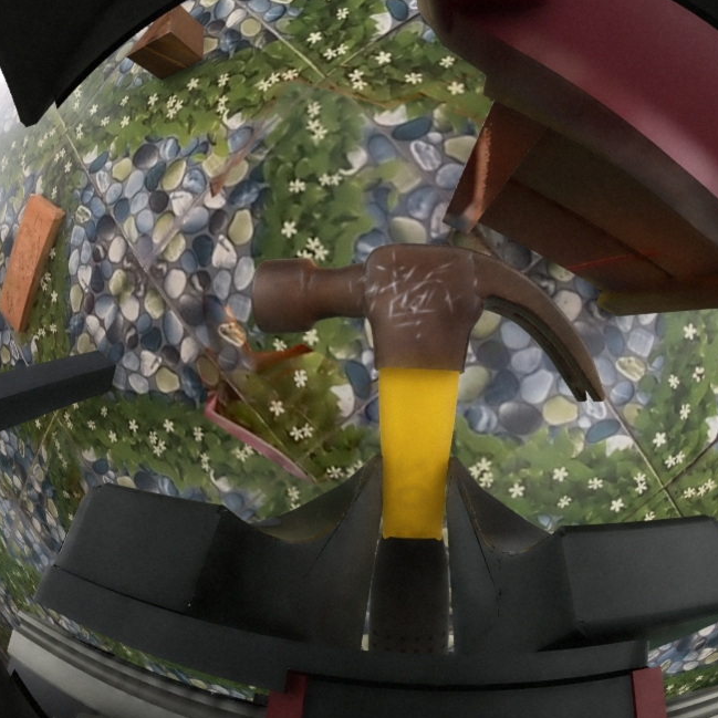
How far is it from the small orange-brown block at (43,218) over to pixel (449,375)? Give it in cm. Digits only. 84.4
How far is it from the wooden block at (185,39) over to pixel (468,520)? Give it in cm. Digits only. 72.0
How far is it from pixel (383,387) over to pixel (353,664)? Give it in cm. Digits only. 11.8
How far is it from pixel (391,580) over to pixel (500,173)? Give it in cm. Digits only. 25.6
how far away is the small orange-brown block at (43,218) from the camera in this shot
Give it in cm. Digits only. 60.7
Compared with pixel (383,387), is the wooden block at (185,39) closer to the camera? No
